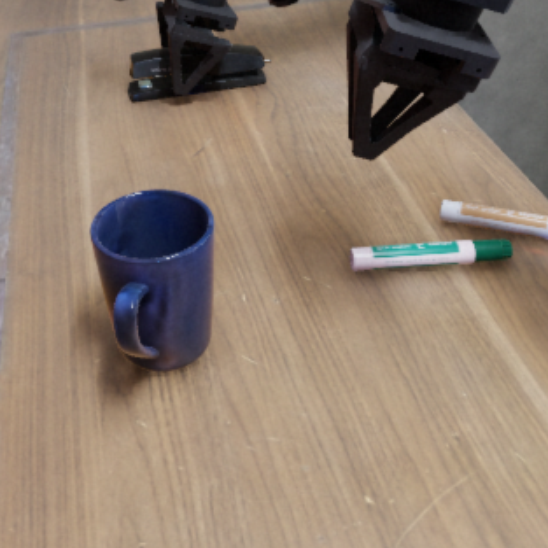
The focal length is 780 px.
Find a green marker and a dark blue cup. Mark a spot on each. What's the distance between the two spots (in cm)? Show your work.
Green marker: at (417, 252), depth ≈ 59.7 cm
Dark blue cup: at (128, 235), depth ≈ 54.8 cm
Offset in the image plane ≈ 21.8 cm
Depth offset = 59.7 - 54.8 = 4.9 cm
Distance = √(offset in the image plane² + depth offset²) = √(21.8² + 4.9²) = 22.3 cm
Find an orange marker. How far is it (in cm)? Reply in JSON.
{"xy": [473, 216], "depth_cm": 63.4}
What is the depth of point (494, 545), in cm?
41.4
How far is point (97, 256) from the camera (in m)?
0.498
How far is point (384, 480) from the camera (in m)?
0.452
